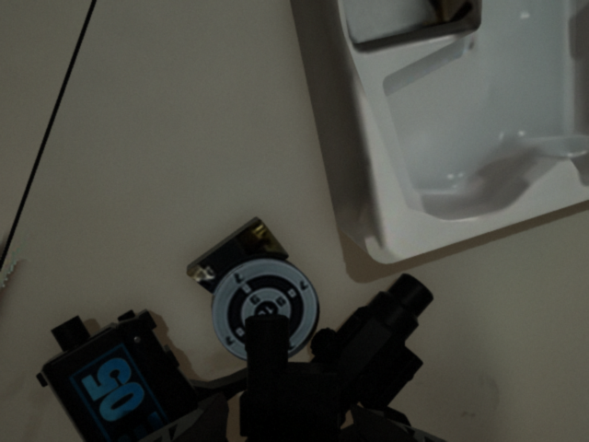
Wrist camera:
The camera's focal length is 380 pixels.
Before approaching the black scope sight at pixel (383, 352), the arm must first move 1.5 inches to the right and 0.4 inches up.
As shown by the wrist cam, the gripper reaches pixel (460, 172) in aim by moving up.
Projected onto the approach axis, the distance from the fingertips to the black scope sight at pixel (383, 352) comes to 1.0 inches.
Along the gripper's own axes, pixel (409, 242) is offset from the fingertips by 1.7 inches to the right, 2.2 inches up and 0.4 inches forward.
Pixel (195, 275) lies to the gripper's left.
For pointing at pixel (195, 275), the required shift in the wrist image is up.
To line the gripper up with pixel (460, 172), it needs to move 2.9 inches to the right.
